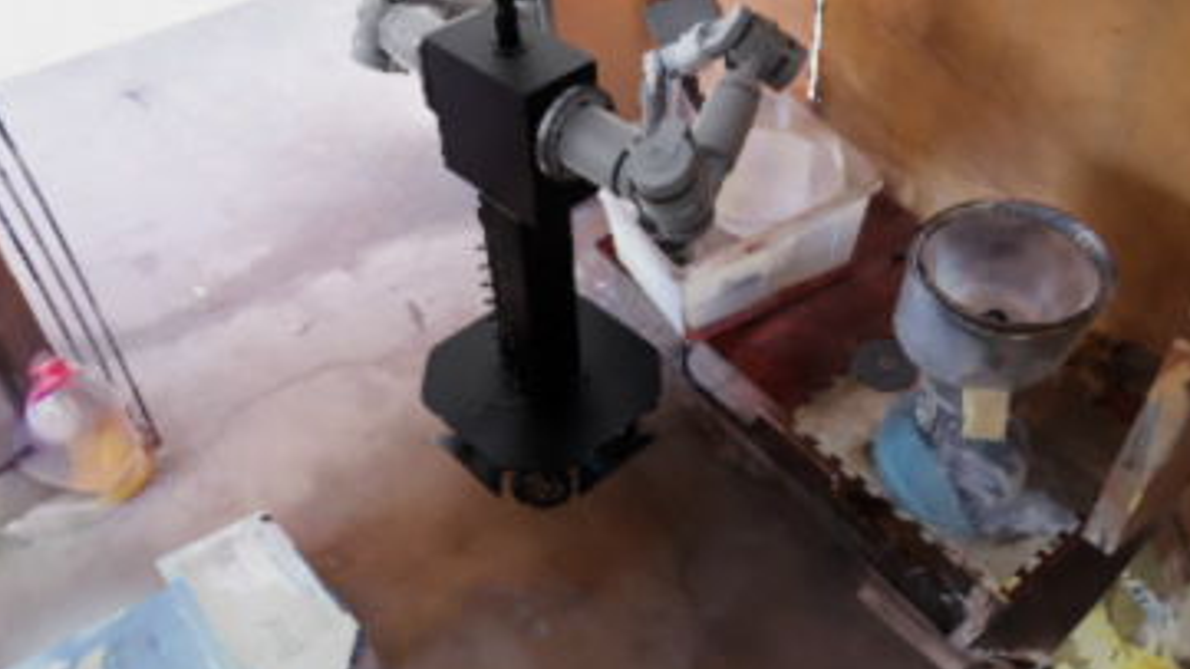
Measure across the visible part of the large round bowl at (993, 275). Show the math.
True size ≈ 19.4 cm
Edges: (1010, 214), (1010, 325)
Size in pixels = 325 - 214 = 111 px
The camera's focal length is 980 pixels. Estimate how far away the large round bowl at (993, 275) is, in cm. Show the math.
Distance = focal length × true size / size in pixels = 980 × 19.4 / 111 = 171.3 cm
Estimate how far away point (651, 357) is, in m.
2.401
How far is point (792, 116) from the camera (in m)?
2.432
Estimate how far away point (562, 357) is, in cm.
226.1
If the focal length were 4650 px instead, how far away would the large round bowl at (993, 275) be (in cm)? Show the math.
Distance = focal length × true size / size in pixels = 4650 × 19.4 / 111 = 812.7 cm
